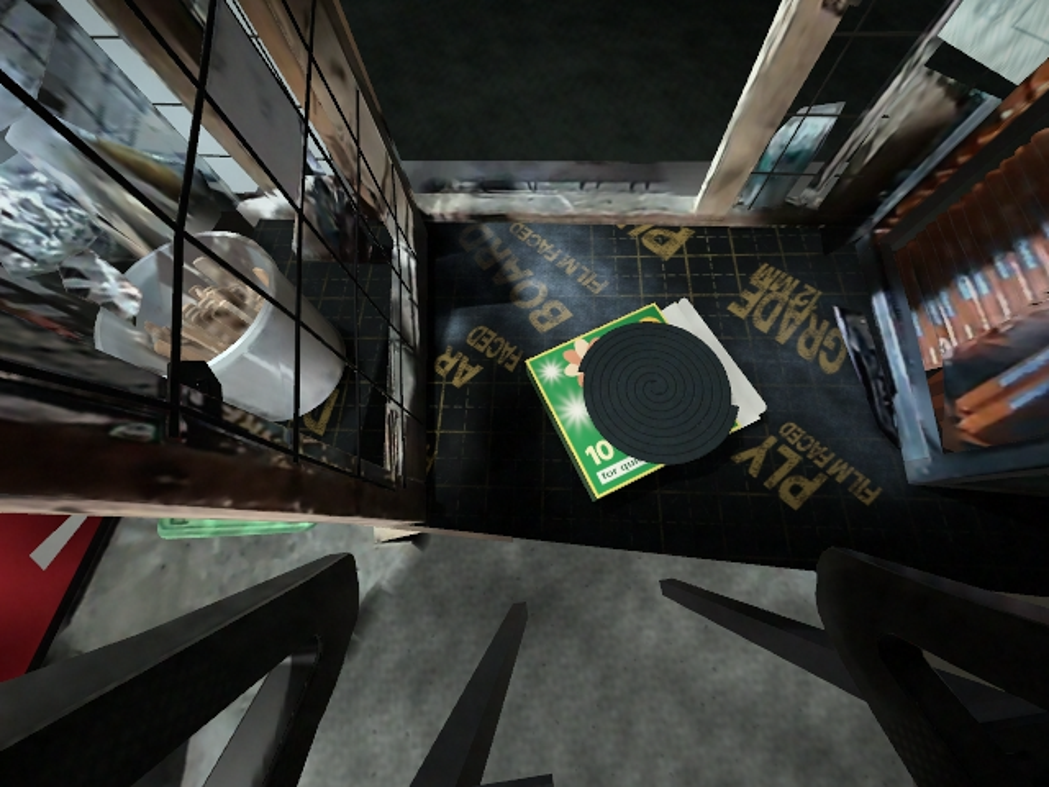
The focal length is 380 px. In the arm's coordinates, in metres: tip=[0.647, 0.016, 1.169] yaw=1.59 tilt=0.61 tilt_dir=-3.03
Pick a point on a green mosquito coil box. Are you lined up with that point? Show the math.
Green mosquito coil box: pixel (613, 471)
Going straight down, the gripper lands at: (553, 539)
Gap right in the image ≈ 0.044 m
Gap up in the image ≈ 0.056 m
Image right, in the arm's axes = (cos(yaw), sin(yaw)) = (cos(1.59), sin(1.59)) = (-0.019, 1.000)
Image up, in the arm's axes = (-sin(yaw), cos(yaw)) = (-1.000, -0.019)
Move = gap right * image right + gap up * image up = 0.044 * (-0.019, 1.000) + 0.056 * (-1.000, -0.019) = (-0.057, 0.043) m
New position = tip + move = (0.647, 0.016) + (-0.057, 0.043) = (0.590, 0.059) m
Distance to move = sqrt((-0.057)^2 + 0.043^2) = 0.071 m
Lined up (within 0.02 m)? 0.071 >= 0.02, so no
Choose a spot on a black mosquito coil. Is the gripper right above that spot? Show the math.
Black mosquito coil: pixel (636, 374)
Going straight down, the gripper lands at: (553, 539)
Gap right in the image ≈ 0.070 m
Gap up in the image ≈ 0.139 m
Image right, in the arm's axes = (cos(yaw), sin(yaw)) = (cos(1.59), sin(1.59)) = (-0.019, 1.000)
Image up, in the arm's axes = (-sin(yaw), cos(yaw)) = (-1.000, -0.019)
Move = gap right * image right + gap up * image up = 0.070 * (-0.019, 1.000) + 0.139 * (-1.000, -0.019) = (-0.140, 0.067) m
New position = tip + move = (0.647, 0.016) + (-0.140, 0.067) = (0.507, 0.083) m
Distance to move = sqrt((-0.140)^2 + 0.067^2) = 0.155 m
Lined up (within 0.02 m)? 0.155 >= 0.02, so no
